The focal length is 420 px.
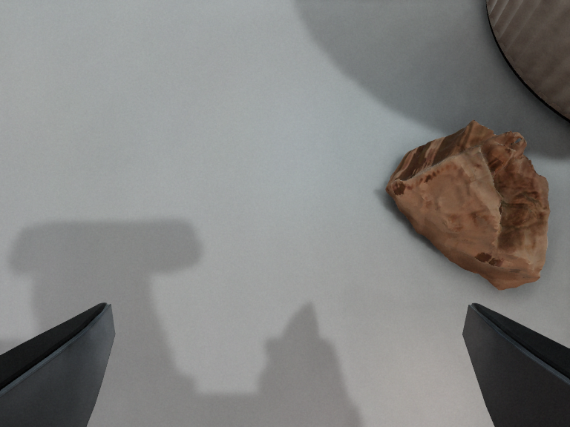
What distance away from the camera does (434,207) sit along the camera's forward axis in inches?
7.36

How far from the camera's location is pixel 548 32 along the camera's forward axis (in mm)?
204

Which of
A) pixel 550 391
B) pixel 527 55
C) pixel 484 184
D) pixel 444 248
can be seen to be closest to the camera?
pixel 550 391

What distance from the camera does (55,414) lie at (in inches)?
3.07

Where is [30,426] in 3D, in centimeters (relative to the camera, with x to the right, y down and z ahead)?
(-4.3, 3.6, 7.2)

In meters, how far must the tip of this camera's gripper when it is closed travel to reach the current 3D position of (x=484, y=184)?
0.108

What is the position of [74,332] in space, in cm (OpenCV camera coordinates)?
(-4.3, 2.5, 8.6)

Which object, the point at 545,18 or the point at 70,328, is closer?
the point at 70,328

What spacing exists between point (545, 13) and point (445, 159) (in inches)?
3.76

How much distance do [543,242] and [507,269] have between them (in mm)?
19

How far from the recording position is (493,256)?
0.181m

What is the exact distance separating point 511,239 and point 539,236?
1.4 cm

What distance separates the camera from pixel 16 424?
0.068m

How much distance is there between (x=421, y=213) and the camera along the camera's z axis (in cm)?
19.4

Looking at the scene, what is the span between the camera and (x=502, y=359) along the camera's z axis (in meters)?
0.086

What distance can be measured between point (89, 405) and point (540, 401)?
8.9 centimetres

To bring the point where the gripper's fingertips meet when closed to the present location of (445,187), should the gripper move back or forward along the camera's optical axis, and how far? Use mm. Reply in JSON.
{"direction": "forward", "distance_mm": 74}

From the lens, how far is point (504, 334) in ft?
0.284

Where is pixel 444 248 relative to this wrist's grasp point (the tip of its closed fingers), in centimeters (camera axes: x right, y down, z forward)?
(7.4, -1.0, 9.5)

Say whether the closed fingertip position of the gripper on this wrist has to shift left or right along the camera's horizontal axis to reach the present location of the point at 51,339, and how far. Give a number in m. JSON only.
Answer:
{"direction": "left", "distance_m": 0.048}

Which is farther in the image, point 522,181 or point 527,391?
point 522,181

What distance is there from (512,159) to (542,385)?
0.127 meters

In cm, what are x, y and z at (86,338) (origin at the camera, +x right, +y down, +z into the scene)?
(-4.2, 2.6, 8.8)

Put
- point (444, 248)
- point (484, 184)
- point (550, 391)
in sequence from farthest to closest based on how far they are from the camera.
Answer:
point (444, 248) → point (484, 184) → point (550, 391)

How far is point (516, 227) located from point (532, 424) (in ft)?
0.391

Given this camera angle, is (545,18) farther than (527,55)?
No

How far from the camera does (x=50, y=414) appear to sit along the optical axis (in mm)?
77
